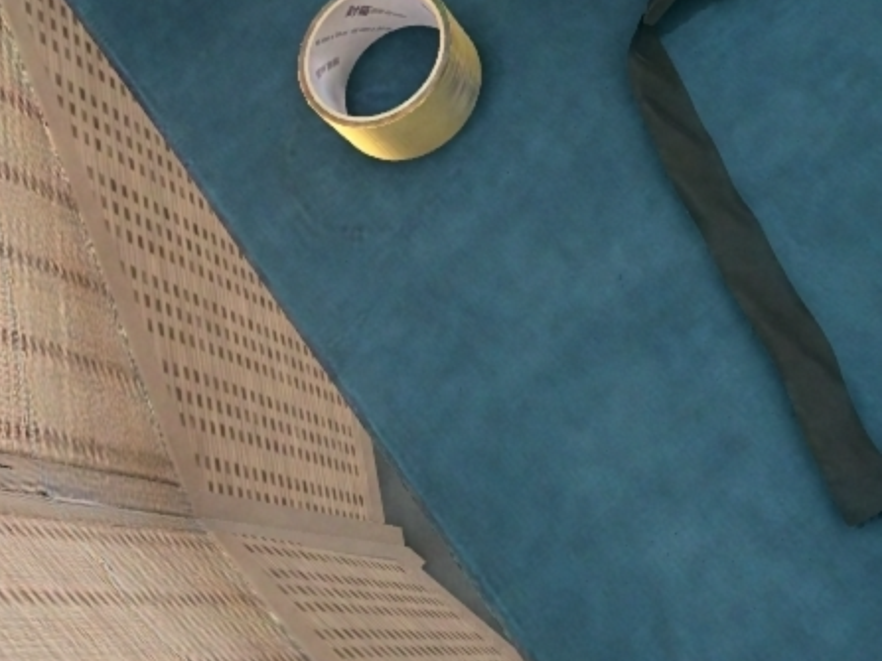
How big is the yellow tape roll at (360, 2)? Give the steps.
Physical span: about 10.1 cm
Edge pixels: (326, 4), (455, 133)
Span in the image = sqrt((455 - 326)^2 + (133 - 4)^2) = 182 px
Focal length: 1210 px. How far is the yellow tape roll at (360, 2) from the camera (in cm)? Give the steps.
Distance = focal length * physical span / span in the image = 1210 * 10.1 / 182 = 67.1 cm
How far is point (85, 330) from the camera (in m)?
0.934
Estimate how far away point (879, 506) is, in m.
0.526
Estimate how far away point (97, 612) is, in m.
0.712
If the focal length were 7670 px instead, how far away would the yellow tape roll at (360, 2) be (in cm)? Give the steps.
Distance = focal length * physical span / span in the image = 7670 * 10.1 / 182 = 425.6 cm
